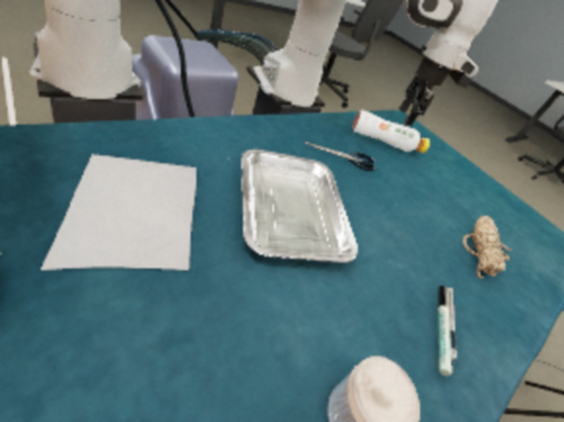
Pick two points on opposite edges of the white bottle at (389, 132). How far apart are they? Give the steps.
Real span ~ 21.2 cm
Edges: (354, 119), (423, 145)
Span in the image = sqrt((423 - 354)**2 + (145 - 119)**2) = 74 px
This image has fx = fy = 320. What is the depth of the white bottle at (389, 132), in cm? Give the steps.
Distance = focal length * real span / span in the image = 320 * 21.2 / 74 = 91.7 cm
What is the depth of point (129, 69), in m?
0.653
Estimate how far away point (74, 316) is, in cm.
33.7
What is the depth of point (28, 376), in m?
0.289
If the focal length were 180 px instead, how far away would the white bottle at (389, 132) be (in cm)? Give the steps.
Distance = focal length * real span / span in the image = 180 * 21.2 / 74 = 51.6 cm
